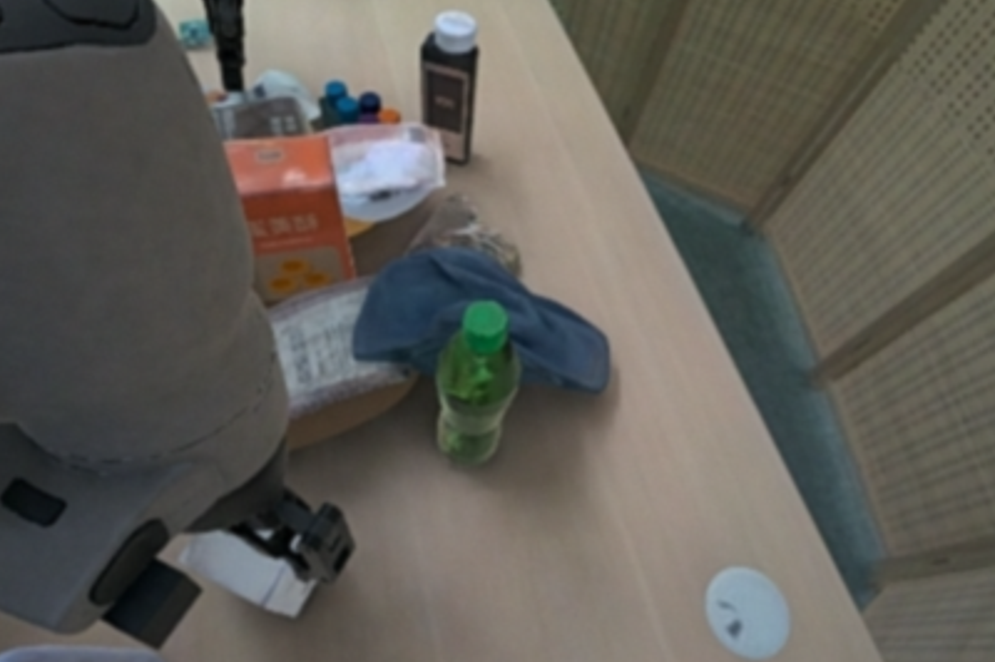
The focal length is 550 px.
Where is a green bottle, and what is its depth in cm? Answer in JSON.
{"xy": [483, 382], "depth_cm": 36.0}
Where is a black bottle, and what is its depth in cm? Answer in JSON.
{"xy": [448, 105], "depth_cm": 60.3}
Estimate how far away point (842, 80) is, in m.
1.242
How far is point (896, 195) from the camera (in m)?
1.181
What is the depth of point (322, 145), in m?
0.442
